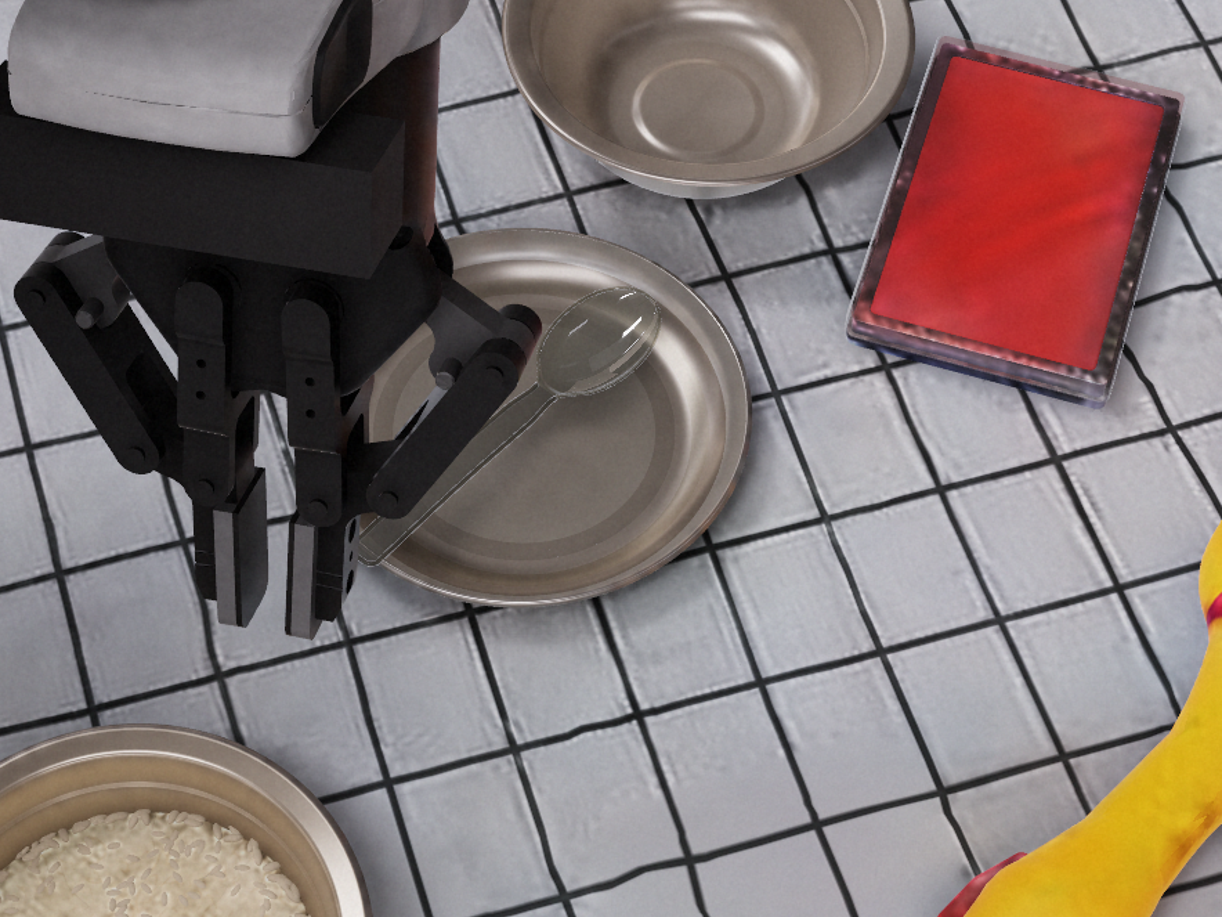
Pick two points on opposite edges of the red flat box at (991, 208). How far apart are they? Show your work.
Real size ≈ 8.5 cm
Opposite edges: (890, 182), (1148, 249)
Size in the image = √((1148 - 890)² + (249 - 182)²) = 267 px
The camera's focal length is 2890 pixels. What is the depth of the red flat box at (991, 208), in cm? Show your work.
Depth = focal length × real size / size in the image = 2890 × 8.5 / 267 = 92.0 cm
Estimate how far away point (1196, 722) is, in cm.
81.0
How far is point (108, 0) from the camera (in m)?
0.590
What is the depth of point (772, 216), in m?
0.950
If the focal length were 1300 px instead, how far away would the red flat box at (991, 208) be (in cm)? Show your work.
Depth = focal length × real size / size in the image = 1300 × 8.5 / 267 = 41.4 cm
